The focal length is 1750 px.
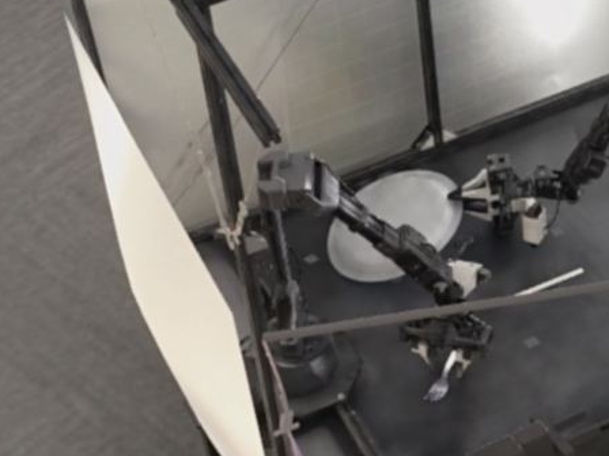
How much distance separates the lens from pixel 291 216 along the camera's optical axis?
3.263 meters

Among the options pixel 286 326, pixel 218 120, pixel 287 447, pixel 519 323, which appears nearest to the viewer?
pixel 218 120

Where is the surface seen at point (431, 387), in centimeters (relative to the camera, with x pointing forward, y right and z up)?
(290.7, 21.1, -26.5)

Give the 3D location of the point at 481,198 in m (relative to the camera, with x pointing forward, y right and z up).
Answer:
(3.085, 0.312, 0.051)

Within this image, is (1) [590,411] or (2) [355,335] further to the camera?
(2) [355,335]

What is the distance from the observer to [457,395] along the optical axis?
2.886 m

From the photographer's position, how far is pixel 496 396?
9.427ft

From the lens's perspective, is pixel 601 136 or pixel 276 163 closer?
pixel 276 163

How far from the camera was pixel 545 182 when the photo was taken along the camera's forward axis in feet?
10.084

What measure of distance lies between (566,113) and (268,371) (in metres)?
1.181

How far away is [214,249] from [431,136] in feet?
1.527

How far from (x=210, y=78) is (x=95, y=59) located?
33.67 inches

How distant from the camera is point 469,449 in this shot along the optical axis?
2799mm

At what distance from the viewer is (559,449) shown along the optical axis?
2.404 m

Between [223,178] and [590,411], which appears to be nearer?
[223,178]

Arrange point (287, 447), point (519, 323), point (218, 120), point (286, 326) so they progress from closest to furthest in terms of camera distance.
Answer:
point (218, 120) < point (287, 447) < point (286, 326) < point (519, 323)

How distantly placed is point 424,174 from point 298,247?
267 mm

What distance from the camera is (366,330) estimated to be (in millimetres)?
3022

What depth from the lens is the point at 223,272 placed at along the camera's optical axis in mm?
3176

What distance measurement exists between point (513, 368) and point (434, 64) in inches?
24.22

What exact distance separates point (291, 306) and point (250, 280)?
48.1 cm

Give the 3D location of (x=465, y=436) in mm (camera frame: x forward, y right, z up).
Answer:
(2820, 259, -336)

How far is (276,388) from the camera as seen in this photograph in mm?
2442
